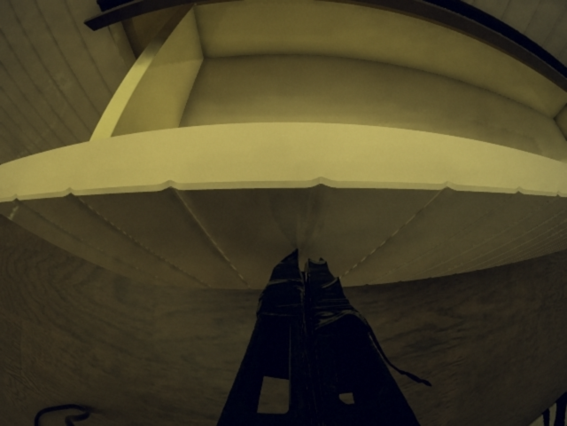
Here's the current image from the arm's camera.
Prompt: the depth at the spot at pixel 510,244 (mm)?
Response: 98 mm

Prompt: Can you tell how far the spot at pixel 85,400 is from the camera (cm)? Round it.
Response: 21 cm

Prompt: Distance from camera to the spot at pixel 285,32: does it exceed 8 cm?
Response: yes

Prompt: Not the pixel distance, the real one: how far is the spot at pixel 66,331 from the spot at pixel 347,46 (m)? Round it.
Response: 0.52 m

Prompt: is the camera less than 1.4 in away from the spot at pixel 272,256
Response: no

